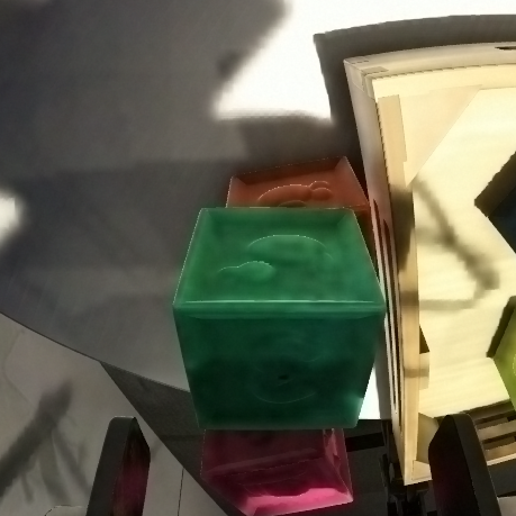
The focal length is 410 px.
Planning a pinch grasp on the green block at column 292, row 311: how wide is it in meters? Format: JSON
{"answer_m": 0.053}
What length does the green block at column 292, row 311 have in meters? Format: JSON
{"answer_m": 0.074}
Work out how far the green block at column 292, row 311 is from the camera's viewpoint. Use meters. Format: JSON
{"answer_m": 0.100}
